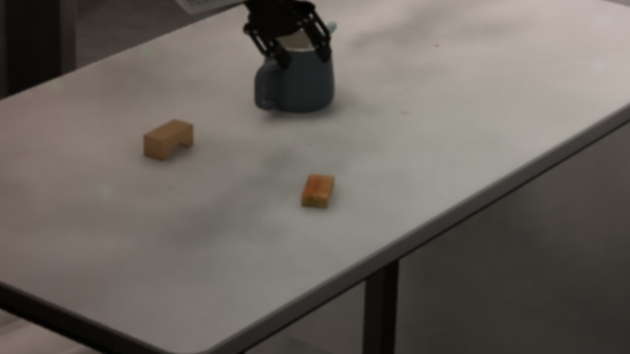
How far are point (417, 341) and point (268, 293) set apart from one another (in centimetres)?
131.2

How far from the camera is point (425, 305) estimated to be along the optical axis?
10.728 ft

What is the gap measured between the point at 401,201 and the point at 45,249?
40.6 cm

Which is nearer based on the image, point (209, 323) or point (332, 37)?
point (209, 323)

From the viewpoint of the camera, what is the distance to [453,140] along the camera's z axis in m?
2.392

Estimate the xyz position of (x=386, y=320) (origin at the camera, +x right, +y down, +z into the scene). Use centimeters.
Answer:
(11.7, 23.3, 325.0)

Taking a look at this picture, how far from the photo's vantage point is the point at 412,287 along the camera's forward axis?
128.99 inches

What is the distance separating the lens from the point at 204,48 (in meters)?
2.651

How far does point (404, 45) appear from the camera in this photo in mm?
2683

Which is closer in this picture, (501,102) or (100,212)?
(100,212)

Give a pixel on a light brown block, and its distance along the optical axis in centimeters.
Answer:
(168, 139), 230.8 centimeters

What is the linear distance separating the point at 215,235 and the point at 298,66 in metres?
0.354

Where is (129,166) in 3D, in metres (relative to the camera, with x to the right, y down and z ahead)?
(-0.214, -0.013, 2.298)

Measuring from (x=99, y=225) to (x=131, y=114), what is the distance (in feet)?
1.029

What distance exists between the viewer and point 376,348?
3268 millimetres

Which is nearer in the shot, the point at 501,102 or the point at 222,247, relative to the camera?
the point at 222,247

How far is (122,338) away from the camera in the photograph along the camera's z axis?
194.2cm

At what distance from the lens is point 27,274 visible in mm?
2045

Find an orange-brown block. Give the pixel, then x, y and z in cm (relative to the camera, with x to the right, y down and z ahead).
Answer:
[317, 187], at (0.3, 1.2, 222.4)
